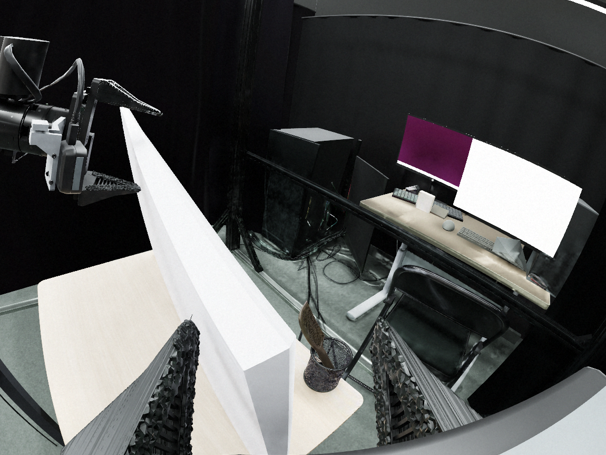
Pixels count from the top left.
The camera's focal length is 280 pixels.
1. How far is the point at (114, 100) beyond where the jaws currently end, along the gripper axis?
Along the gripper's pointing direction, the point at (114, 100) lies ahead of the fingertips by 7.8 inches.
2. Tell me which is closer to the gripper: the dark brown comb seen at (309, 331) or the point at (1, 149).
Of the point at (1, 149) and the dark brown comb seen at (309, 331), the fingertips are closer to the point at (1, 149).
3. Which way must you shift to be aligned with the point at (114, 100): left or right?
Horizontally, the point at (114, 100) is offset from the gripper to the left.
